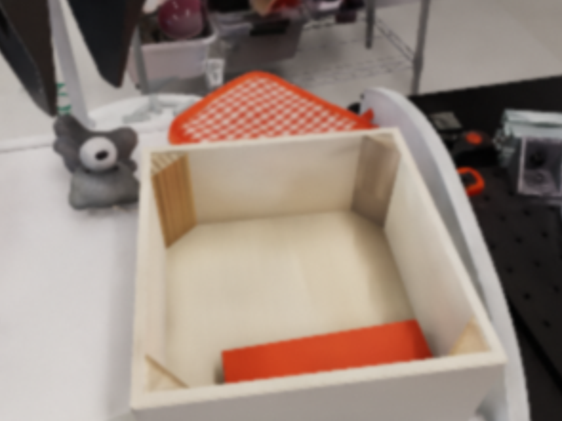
Pick the farther one: the point at 96,2 or the wooden box at 294,233. Answer in a sentence. -> As for the point at 96,2 and the wooden box at 294,233, the farther away is the wooden box at 294,233.
I need to know: is the grey plushy at 96,176 over 200 mm from the camera? Write 1 for yes and 0 for no. -> 1
does the point at 492,180 sit further than 300 mm away from the lens
Write 1 for yes and 0 for no. -> 1
How far away from the viewer does the point at 461,360 sit? Answer in a sentence. -> The point at 461,360 appears at a camera distance of 198 mm.
Depth to the point at 557,353, please. Answer in a sentence. -> Looking through the camera, the point at 557,353 is about 400 mm away.
Can you tell how far the point at 42,311 is from the camera? Answer in a sentence. -> The point at 42,311 appears at a camera distance of 277 mm.
What depth would a depth sensor at the camera report for the point at 4,111? Answer in a sentence. -> Seen from the camera, the point at 4,111 lies at a depth of 1714 mm.
